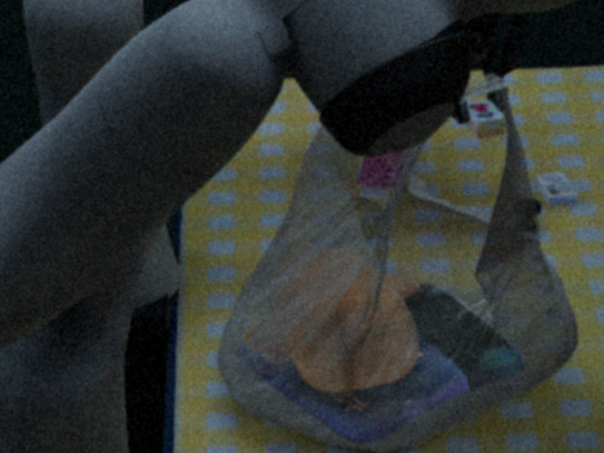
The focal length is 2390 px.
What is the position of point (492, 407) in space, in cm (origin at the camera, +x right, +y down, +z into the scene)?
(17.7, 16.9, 223.2)

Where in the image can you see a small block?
(481,127)

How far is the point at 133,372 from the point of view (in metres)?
2.401

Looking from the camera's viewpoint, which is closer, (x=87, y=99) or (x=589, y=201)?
(x=87, y=99)

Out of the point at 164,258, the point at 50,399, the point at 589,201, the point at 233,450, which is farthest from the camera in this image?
the point at 589,201

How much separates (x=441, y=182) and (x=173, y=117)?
1026 millimetres

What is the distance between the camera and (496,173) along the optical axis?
263.5 centimetres

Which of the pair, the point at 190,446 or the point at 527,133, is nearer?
the point at 190,446

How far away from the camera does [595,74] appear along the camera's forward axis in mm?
2844

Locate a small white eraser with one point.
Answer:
[553, 184]

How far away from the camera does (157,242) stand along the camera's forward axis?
2.377 metres

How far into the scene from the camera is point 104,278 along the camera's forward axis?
1828mm

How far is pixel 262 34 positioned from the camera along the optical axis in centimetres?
162.5

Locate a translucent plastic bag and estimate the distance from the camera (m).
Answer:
(449, 312), 2.134 m

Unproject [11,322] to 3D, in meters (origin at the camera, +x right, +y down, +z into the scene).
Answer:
(-0.212, 0.070, 1.743)

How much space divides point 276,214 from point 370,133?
0.954 m

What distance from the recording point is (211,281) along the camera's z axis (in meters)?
2.449

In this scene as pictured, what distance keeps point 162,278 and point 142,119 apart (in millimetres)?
765

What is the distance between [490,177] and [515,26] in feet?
0.710

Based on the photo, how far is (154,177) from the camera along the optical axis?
65.58 inches
